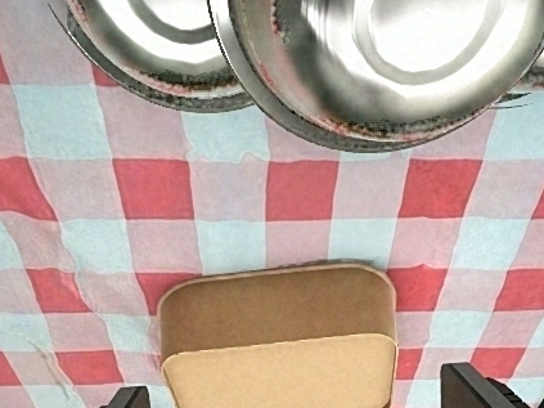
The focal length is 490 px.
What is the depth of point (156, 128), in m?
0.25
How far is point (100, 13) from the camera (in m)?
0.18
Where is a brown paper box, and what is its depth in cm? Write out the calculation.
Pixel: (313, 375)
Opposite edges: (160, 358), (397, 338)
Span in the image = √((397 − 160)² + (358 − 338)²) = 238 px
Physical span ≈ 14.0 cm
Depth = focal length × physical span ÷ span in the image = 490 × 14.0 ÷ 238 = 28.8 cm
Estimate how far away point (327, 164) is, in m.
0.27
